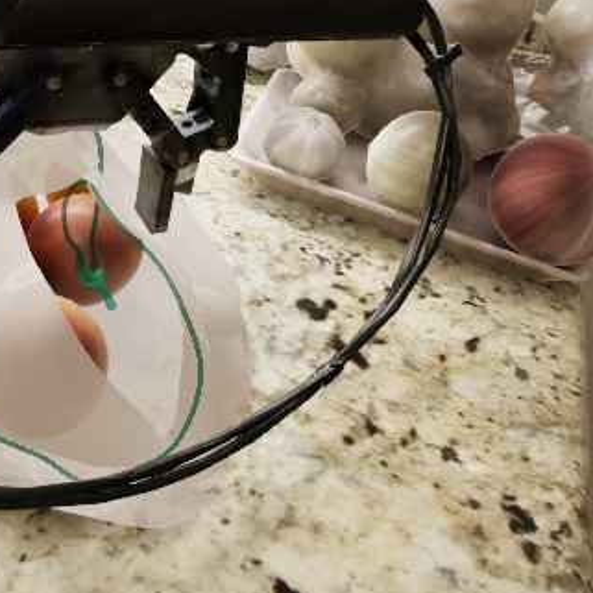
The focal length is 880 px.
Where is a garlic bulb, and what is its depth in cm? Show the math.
Location: (300, 141)
Opposite edges: (267, 127), (342, 157)
Span in pixels = sqrt((342 - 267)**2 + (157 - 127)**2) = 81 px
True span ~ 5.8 cm
Distance from the camera = focal length * true span / span in pixels = 880 * 5.8 / 81 = 63.0 cm
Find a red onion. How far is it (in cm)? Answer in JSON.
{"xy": [544, 207], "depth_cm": 60.2}
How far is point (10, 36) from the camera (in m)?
0.213
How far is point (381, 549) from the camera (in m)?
0.435
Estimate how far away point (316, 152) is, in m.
0.626
